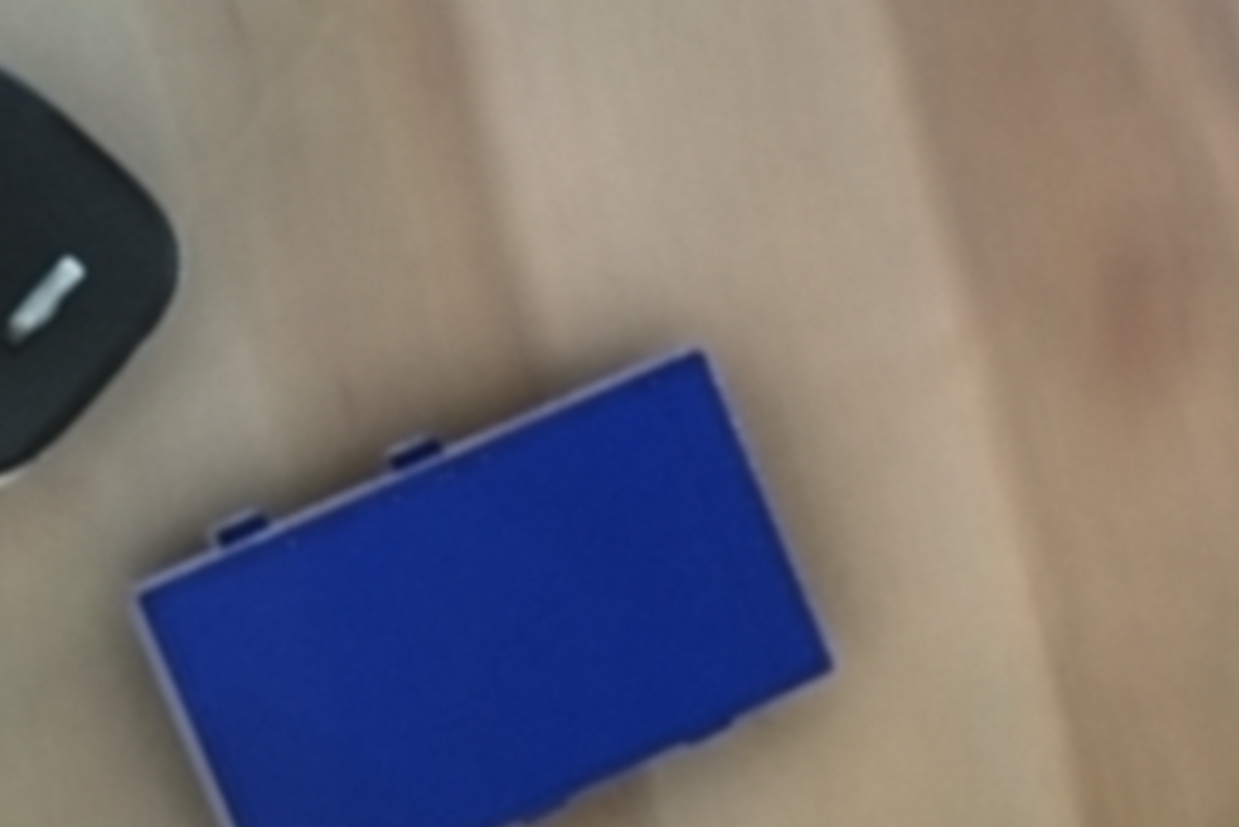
How much jaw opening does the blue box at (437,685) require (centimetres)?
3.6
Find the depth of the blue box at (437,685). Answer in centimetres.
19.8
how long the blue box at (437,685) in real life
Answer in centimetres.
5.9
